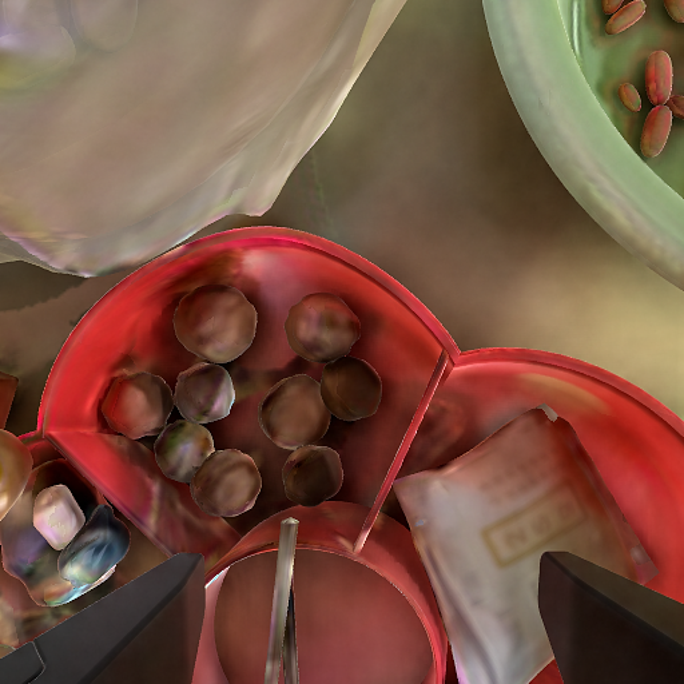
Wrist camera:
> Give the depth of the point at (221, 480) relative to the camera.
9.1 in
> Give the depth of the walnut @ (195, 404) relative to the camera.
9.2 in
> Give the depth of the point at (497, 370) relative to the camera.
8.8 in
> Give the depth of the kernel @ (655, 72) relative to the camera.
8.9 in
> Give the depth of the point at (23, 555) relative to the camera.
9.3 in
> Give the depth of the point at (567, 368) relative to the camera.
7.5 in
